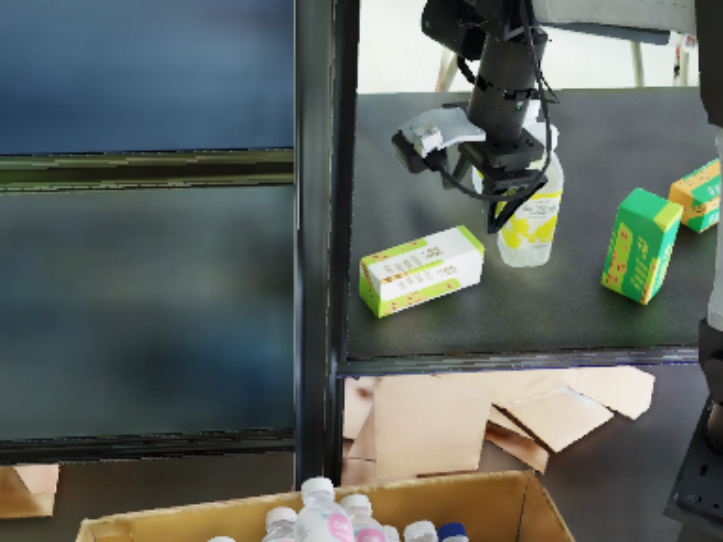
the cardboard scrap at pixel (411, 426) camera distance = 1.72 meters.
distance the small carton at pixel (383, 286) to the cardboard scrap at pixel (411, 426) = 0.56 meters.
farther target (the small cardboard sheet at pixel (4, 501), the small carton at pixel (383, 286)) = The small cardboard sheet.
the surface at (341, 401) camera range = 1.22 meters.
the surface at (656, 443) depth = 1.73 meters.
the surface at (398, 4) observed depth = 2.88 meters.
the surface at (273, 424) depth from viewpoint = 1.25 meters.
